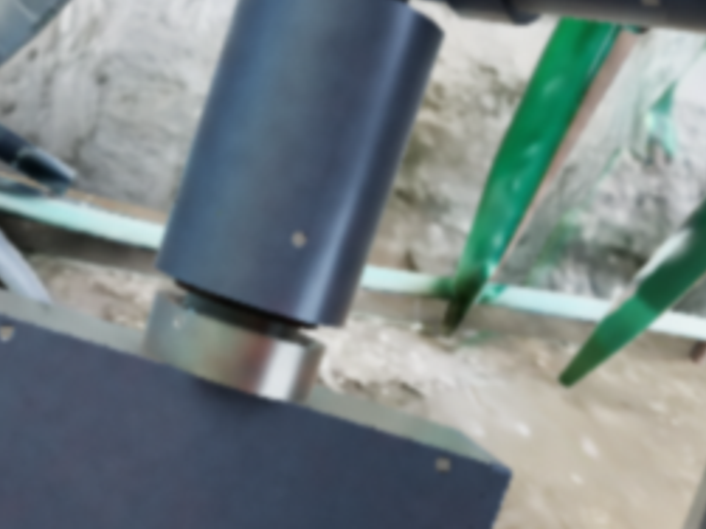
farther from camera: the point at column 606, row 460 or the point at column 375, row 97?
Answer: That would be the point at column 606, row 460.
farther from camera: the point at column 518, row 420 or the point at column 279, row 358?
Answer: That would be the point at column 518, row 420.
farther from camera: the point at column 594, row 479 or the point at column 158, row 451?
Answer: That would be the point at column 594, row 479.
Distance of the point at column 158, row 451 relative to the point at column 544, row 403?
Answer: I'd say 52.3 cm.
